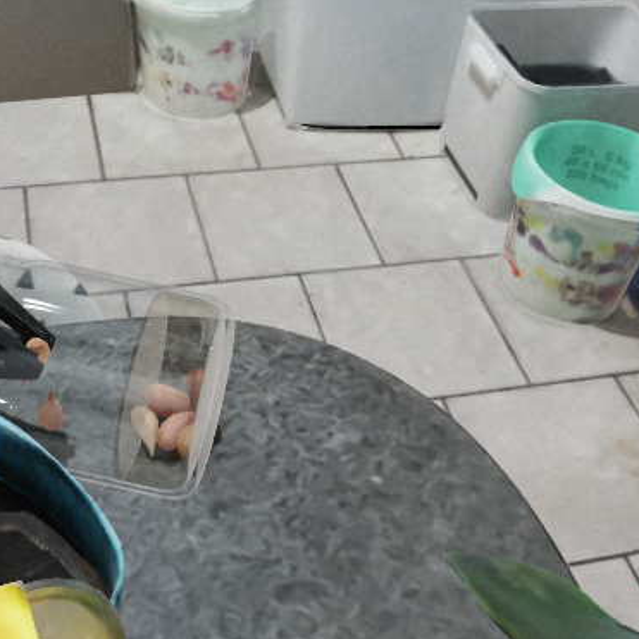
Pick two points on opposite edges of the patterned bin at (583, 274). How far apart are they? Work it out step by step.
Actual size ≈ 36.6 cm
Edges: (518, 304), (630, 131)
Apparent size = √((630 − 518)² + (304 − 131)²) = 206 px
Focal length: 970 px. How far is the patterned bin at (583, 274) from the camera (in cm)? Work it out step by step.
Depth = focal length × actual size / apparent size = 970 × 36.6 / 206 = 172.3 cm
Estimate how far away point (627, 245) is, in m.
1.604
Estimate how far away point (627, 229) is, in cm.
157.1
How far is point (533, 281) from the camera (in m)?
1.709
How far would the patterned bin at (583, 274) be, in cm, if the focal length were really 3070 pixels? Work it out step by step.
Depth = focal length × actual size / apparent size = 3070 × 36.6 / 206 = 545.4 cm
